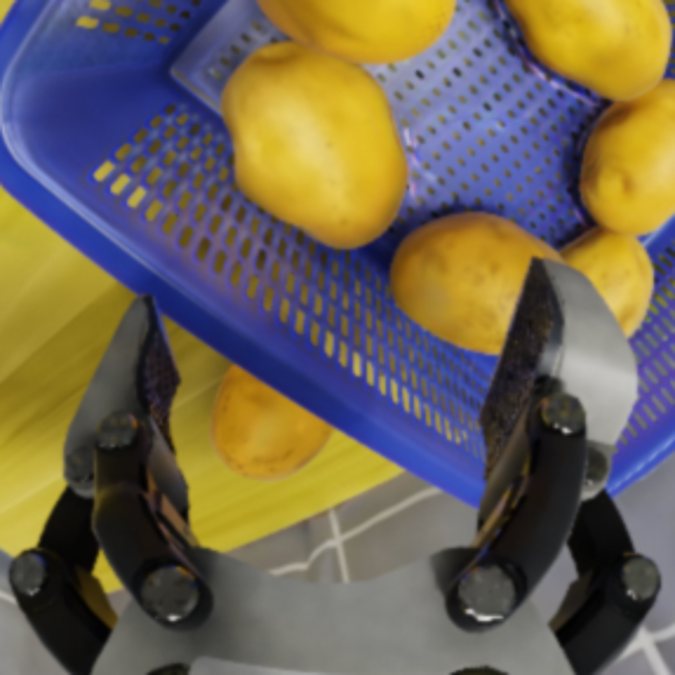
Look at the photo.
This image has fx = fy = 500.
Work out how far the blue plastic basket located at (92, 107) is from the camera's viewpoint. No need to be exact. Its depth is about 6 in.
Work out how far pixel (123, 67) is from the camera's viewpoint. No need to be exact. Its depth is about 6 in.
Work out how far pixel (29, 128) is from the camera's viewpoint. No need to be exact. Its depth is about 5 in.
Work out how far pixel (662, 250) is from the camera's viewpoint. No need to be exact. Its depth is about 11 in.
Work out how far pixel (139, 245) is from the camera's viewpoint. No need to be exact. Its depth is about 5 in.
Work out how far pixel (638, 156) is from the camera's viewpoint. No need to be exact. Its depth is about 7 in.
